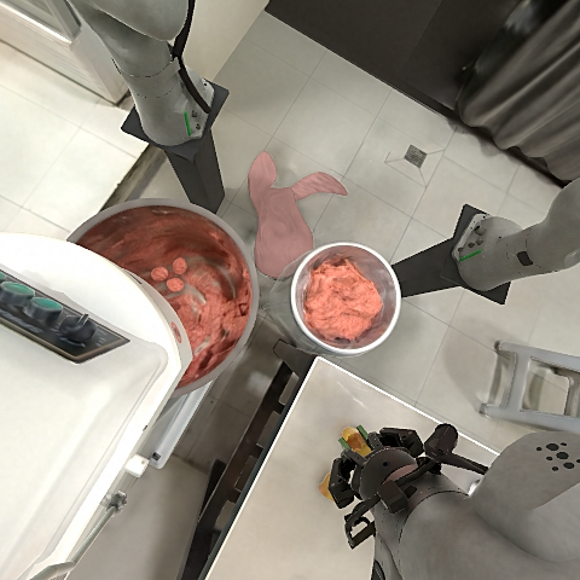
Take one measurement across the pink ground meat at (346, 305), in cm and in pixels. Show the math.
Physical span ≈ 27.7 cm
Edge pixels: (346, 246), (346, 349)
Apparent span = 349 - 246 = 103 px
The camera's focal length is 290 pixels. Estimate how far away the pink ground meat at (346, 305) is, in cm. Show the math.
Distance from the camera = focal length * physical span / apparent span = 290 * 27.7 / 103 = 78.0 cm
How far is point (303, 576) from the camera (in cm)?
44.4
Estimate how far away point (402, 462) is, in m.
0.299
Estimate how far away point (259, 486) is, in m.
0.454
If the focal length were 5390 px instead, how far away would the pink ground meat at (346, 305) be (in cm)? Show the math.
Distance from the camera = focal length * physical span / apparent span = 5390 * 27.7 / 103 = 1449.5 cm
